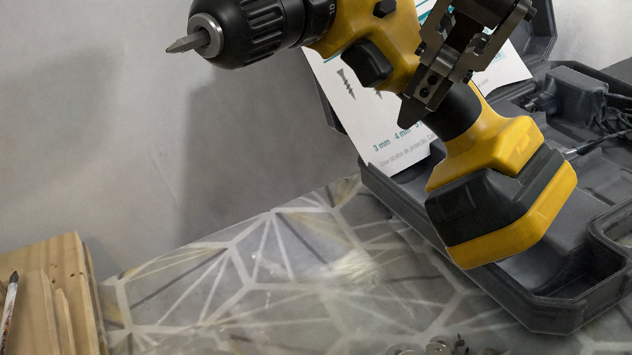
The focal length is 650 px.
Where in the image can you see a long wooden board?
[94, 296]

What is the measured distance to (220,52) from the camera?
289mm

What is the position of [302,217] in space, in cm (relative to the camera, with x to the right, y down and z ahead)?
(-1.1, 3.4, 54.8)

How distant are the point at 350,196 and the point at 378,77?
8.87 inches

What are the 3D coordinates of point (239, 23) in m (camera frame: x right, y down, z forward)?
(-0.034, -0.067, 0.282)

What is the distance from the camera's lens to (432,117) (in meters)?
0.377

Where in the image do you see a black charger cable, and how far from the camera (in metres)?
[610,129], 0.576 metres

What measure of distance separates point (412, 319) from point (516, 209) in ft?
0.447

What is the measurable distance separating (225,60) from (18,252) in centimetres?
32.0

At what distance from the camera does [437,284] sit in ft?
1.540

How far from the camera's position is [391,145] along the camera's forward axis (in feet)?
1.786

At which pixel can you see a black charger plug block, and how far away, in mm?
(559, 99), 596 mm

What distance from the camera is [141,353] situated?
45.3 centimetres

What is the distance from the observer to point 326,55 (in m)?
0.349

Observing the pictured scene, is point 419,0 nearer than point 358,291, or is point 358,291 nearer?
point 358,291

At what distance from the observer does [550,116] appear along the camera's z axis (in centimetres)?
60.7

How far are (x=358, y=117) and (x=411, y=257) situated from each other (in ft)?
0.404

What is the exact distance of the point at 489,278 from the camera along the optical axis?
431 mm

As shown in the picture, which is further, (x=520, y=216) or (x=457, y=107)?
(x=457, y=107)

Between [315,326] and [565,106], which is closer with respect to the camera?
[315,326]
